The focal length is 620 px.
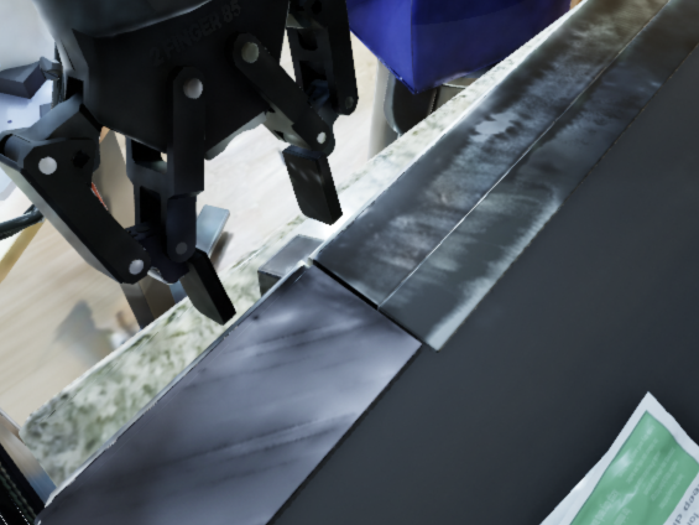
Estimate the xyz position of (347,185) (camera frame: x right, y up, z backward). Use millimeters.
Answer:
(-3, 75, -593)

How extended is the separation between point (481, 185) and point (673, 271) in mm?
64

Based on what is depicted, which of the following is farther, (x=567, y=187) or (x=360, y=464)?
(x=567, y=187)

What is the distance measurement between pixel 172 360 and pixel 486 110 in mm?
340

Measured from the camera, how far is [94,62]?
0.570 ft

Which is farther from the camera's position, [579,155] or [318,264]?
[579,155]

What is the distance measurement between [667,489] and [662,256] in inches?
3.05

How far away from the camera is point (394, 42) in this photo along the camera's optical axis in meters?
1.01

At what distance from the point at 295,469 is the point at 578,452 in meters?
0.07

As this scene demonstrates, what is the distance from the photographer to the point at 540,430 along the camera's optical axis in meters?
0.16

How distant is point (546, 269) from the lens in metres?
0.19

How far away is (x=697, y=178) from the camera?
21.4cm

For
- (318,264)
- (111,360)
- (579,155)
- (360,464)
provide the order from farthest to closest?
1. (111,360)
2. (579,155)
3. (318,264)
4. (360,464)

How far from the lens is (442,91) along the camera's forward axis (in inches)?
41.26

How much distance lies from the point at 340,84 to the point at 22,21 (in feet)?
2.17

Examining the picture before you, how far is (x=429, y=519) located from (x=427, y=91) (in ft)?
3.11

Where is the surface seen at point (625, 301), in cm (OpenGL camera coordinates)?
(8.1, -1.1, -18.5)

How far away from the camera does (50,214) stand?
0.618 ft

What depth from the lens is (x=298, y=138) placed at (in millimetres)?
249

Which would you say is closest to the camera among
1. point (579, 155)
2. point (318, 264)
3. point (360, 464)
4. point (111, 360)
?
point (360, 464)

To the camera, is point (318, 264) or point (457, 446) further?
point (318, 264)

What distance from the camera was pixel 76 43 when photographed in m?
0.17

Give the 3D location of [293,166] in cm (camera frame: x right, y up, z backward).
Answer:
(-2.5, 4.2, -27.0)
